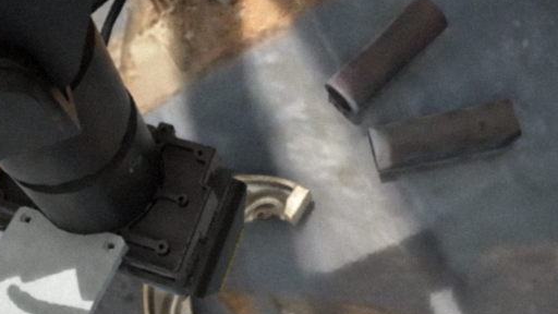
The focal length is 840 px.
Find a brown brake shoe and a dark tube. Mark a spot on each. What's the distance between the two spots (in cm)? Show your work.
Brown brake shoe: pixel (171, 309), depth: about 47.1 cm
Dark tube: pixel (388, 60), depth: about 49.0 cm
Offset in the image plane: about 19.0 cm
Depth offset = 49.0 - 47.1 = 1.9 cm
Total distance = sqrt(offset in the image plane^2 + depth offset^2) = sqrt(19.0^2 + 1.9^2) = 19.1 cm
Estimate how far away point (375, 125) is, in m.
0.506
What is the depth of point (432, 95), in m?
0.506
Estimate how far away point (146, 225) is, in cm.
35.9
